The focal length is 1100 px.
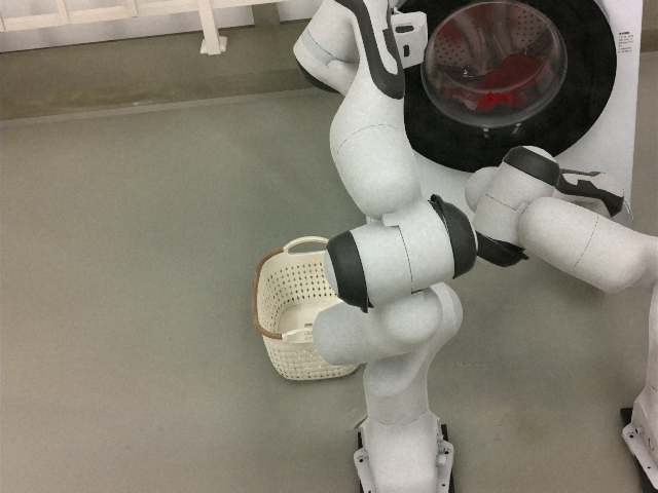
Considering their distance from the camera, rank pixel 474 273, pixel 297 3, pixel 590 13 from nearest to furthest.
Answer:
pixel 590 13, pixel 474 273, pixel 297 3

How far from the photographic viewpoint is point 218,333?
2421mm

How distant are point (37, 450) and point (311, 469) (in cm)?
56.6

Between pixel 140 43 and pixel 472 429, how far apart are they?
183.3 centimetres

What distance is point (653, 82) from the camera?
301.9cm

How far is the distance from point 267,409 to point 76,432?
39.2 cm

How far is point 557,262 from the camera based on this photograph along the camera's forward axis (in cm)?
181.0

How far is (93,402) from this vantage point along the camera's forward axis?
229.9cm

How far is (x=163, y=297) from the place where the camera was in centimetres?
254.3

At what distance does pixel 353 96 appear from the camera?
1.578m

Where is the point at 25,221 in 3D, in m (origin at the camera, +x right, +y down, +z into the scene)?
(-0.789, -0.065, 2.859)

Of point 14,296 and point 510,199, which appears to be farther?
point 14,296

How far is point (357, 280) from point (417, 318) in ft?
0.391

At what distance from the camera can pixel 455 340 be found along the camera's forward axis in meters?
2.312

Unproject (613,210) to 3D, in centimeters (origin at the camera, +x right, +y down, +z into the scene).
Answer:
(56.8, -7.3, 220.0)

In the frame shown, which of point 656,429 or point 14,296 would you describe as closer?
point 656,429

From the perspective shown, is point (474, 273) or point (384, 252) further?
point (474, 273)

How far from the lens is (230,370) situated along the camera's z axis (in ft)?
7.625

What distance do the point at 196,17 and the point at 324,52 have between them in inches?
74.80

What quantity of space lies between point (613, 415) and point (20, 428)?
1190 millimetres

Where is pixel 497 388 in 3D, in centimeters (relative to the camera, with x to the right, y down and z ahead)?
(33.5, 28.3, 218.9)

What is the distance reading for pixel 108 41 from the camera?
11.649 ft

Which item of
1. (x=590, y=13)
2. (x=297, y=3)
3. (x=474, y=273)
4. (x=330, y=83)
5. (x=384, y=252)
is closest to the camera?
(x=384, y=252)
